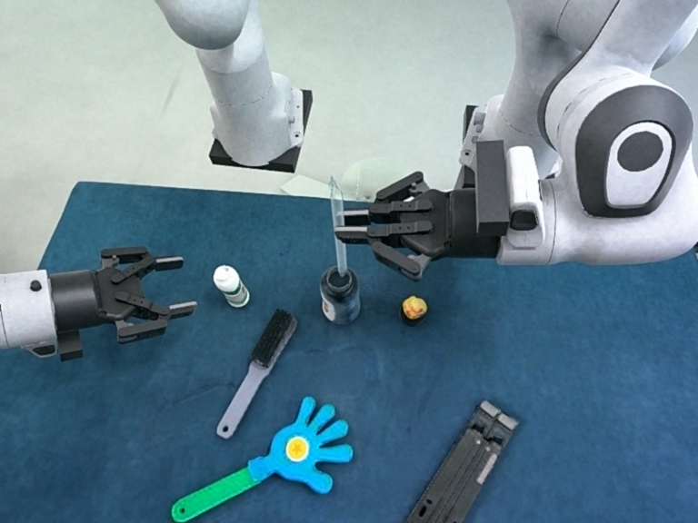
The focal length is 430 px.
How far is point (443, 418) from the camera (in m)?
0.654
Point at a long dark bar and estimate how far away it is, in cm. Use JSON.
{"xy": [456, 473], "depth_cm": 60.3}
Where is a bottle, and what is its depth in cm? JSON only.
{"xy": [334, 287], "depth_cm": 61.5}
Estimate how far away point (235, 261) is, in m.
0.778
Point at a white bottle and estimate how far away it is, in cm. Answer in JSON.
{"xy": [237, 298], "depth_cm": 70.0}
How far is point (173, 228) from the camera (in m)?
0.810
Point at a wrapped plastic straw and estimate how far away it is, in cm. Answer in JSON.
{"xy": [338, 195], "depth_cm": 43.3}
